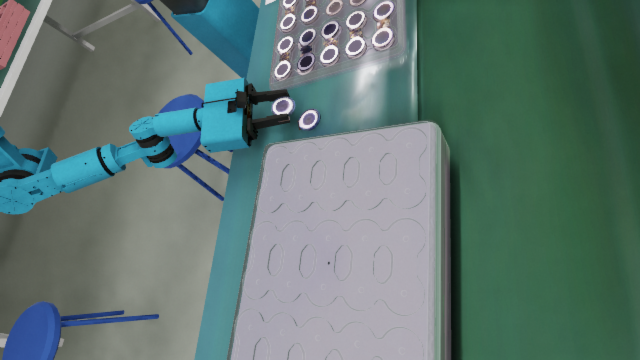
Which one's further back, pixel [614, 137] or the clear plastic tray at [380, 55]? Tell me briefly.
My answer is the clear plastic tray at [380, 55].
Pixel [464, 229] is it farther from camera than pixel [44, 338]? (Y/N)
N
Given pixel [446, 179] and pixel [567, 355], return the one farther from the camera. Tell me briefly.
Pixel [446, 179] is further away.
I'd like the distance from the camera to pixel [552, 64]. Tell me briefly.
It's 56.5cm away.
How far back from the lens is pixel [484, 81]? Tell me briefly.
Around 60.9cm.
